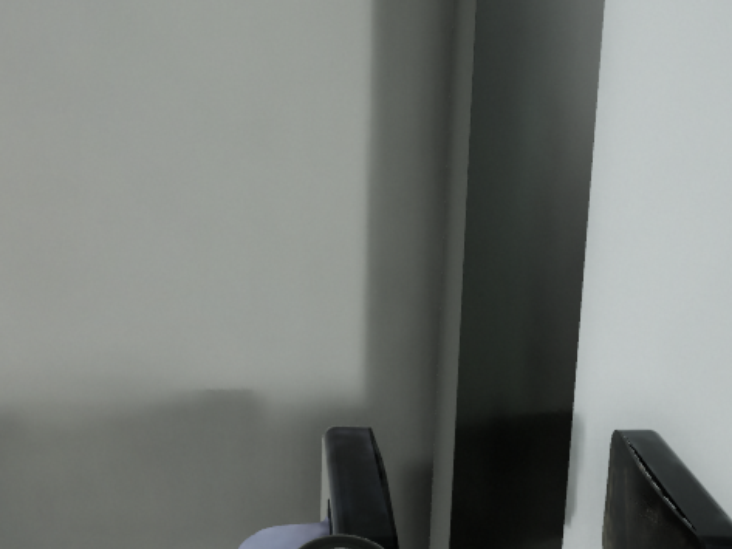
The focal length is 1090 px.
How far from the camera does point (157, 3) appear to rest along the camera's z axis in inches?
6.51

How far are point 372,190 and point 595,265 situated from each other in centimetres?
3.7

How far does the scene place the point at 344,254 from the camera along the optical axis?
0.18 m

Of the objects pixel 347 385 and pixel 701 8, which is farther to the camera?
pixel 347 385

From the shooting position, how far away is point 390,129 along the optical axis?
0.17m

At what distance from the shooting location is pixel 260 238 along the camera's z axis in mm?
177

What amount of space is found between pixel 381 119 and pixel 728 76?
0.172ft

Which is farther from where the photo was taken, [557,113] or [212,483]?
[212,483]

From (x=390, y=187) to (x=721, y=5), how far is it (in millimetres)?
57

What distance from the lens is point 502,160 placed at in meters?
0.16

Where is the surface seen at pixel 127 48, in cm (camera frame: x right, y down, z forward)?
(-3.7, -3.5, 16.7)

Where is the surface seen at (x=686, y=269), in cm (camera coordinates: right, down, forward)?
(5.0, -0.1, 17.2)

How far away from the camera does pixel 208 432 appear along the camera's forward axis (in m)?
0.18

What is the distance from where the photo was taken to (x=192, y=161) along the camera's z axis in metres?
0.17

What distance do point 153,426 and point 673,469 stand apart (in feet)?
0.28

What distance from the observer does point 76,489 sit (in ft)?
0.60

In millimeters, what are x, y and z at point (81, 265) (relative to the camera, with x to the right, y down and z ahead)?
(-46, -1, 174)

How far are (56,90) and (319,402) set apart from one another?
6.7 centimetres

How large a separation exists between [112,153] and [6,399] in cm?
4.5

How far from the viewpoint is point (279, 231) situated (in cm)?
17.7
